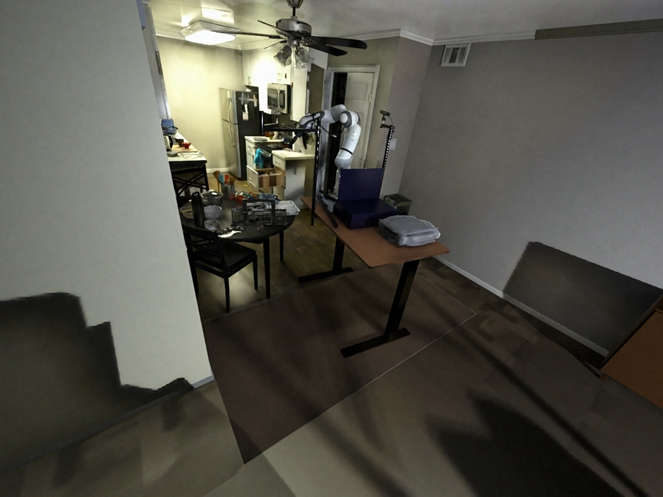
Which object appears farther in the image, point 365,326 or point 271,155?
point 271,155

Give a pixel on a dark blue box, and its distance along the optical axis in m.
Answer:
(366, 183), 2.172 m

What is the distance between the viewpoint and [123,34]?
0.869 m

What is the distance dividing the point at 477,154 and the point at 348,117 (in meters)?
1.635

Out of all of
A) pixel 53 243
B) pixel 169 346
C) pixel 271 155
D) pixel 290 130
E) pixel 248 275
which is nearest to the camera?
pixel 53 243

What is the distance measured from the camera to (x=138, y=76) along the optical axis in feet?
3.063

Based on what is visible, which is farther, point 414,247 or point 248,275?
point 248,275

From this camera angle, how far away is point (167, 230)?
1.222 m

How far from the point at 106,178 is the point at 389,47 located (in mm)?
3040

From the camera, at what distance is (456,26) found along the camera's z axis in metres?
2.395

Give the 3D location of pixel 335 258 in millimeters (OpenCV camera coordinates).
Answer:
(43, 112, 2966)

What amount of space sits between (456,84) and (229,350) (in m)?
3.445

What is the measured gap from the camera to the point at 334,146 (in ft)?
13.589

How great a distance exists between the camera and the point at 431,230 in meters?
1.908

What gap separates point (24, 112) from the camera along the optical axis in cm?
82.7

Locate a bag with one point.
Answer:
(412, 237)

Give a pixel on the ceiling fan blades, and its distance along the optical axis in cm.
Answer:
(316, 42), 220.4 cm

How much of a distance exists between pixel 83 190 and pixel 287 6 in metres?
2.463

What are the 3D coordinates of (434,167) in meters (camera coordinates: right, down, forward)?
(1.286, -1.003, 3.324)

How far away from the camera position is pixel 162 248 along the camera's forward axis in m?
1.246

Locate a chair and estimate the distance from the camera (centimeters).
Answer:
(226,254), 236.6 centimeters
